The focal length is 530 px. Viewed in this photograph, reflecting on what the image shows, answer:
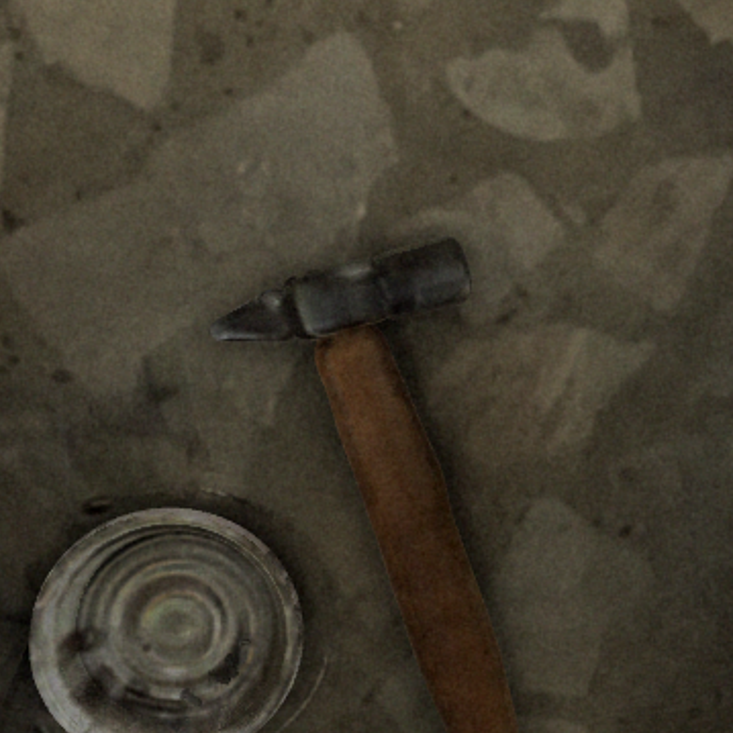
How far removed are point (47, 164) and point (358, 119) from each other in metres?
0.15

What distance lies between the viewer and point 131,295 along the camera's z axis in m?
0.27

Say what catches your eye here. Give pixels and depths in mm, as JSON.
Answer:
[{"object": "round shallow dish", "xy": [135, 611], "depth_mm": 273}, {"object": "hammer", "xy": [450, 656], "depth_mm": 238}]

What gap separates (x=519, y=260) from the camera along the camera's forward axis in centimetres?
26.7

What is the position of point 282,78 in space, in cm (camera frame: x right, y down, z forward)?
(-3.7, -13.9, 26.4)

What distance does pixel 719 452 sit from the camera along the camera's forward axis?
26.9cm

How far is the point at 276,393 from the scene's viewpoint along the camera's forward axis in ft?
0.89

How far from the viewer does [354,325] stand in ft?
0.75

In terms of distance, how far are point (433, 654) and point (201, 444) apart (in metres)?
0.15

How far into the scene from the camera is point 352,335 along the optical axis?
232mm

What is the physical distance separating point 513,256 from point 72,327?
21.9cm

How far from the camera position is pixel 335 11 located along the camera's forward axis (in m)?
0.26

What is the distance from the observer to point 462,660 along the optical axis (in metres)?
0.24

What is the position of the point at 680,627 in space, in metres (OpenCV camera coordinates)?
(0.174, 0.143, 0.273)

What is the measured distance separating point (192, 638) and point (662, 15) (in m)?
0.39
